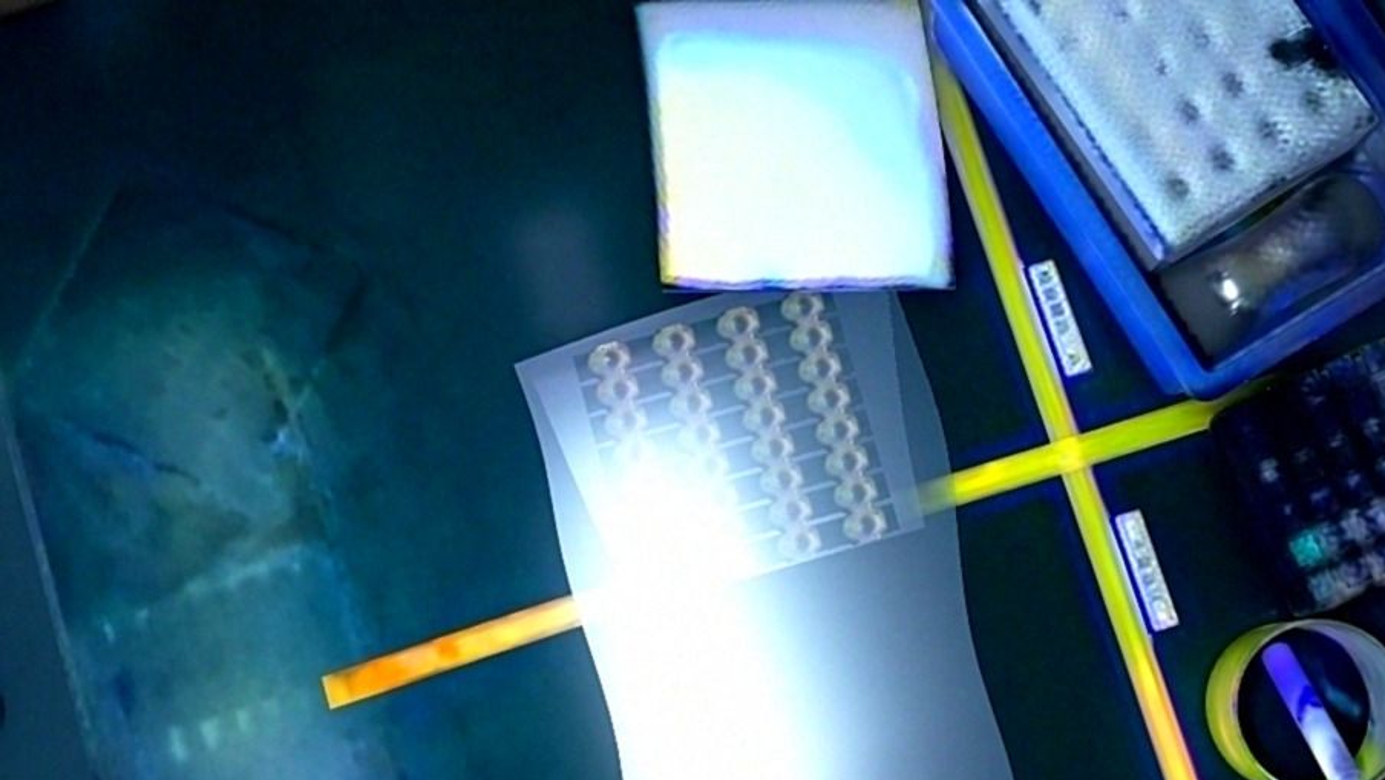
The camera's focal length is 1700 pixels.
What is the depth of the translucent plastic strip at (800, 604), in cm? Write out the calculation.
Real span ≈ 19.1 cm
Edge pixels: (591, 653), (960, 567)
Span in pixels = √((960 − 591)² + (653 − 567)²) = 379 px
Distance from the camera = focal length × real span / span in pixels = 1700 × 19.1 / 379 = 85.7 cm
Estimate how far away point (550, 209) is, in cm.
89.0
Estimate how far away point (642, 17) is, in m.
0.895
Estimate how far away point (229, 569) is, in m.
0.866
